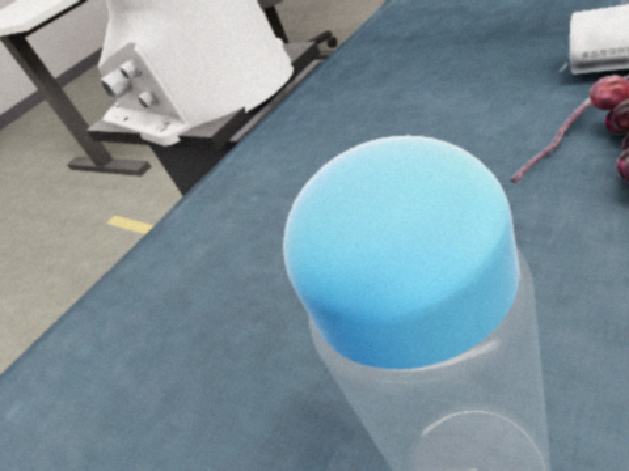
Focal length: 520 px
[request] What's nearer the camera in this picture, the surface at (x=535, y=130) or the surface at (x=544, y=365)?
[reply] The surface at (x=544, y=365)
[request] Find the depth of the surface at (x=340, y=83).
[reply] 469 mm
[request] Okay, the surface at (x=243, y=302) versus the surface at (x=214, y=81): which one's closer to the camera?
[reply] The surface at (x=243, y=302)
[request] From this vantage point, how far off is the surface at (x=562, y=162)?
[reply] 288 mm
